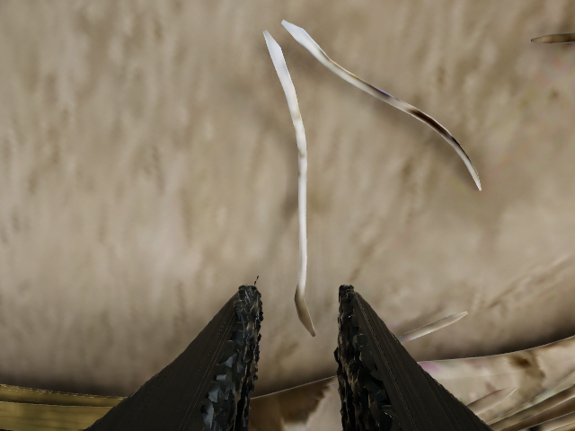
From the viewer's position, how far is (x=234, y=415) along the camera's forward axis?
0.227 ft

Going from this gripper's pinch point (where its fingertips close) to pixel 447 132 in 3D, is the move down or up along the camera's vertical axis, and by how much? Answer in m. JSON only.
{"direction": "up", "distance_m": 0.044}

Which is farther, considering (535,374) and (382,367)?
(535,374)

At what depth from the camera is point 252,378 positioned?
0.296ft

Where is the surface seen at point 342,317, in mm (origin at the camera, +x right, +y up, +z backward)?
(12, -22, -89)

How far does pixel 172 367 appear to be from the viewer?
6.2 cm

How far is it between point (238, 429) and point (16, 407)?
0.077 meters

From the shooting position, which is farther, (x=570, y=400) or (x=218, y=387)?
(x=570, y=400)

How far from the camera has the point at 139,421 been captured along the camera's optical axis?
0.050 m

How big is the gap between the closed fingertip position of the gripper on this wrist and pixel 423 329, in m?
0.042

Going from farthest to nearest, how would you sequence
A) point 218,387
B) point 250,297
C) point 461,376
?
point 461,376, point 250,297, point 218,387

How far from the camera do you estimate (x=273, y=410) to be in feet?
0.369

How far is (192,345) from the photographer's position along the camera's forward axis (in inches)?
2.70

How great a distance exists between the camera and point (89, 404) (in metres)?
0.118

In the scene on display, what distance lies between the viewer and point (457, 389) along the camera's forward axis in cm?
10.8

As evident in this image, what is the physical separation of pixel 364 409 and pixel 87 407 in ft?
0.297

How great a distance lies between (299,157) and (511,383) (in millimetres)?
83

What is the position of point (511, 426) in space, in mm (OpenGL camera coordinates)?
(59, -56, -107)

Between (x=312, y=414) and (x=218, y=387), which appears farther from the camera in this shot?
(x=312, y=414)

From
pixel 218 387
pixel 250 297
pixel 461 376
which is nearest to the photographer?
pixel 218 387

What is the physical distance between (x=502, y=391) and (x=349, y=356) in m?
0.053

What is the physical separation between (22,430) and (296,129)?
4.41 inches

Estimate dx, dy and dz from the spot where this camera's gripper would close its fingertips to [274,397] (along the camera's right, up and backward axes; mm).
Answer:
(-6, -29, -14)

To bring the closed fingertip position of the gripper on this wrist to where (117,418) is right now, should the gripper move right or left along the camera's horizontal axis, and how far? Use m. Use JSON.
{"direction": "left", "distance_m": 0.024}

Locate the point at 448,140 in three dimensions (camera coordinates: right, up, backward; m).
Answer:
(0.042, 0.020, -0.106)

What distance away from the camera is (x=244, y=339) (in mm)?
79

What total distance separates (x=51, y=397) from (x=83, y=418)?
1.3cm
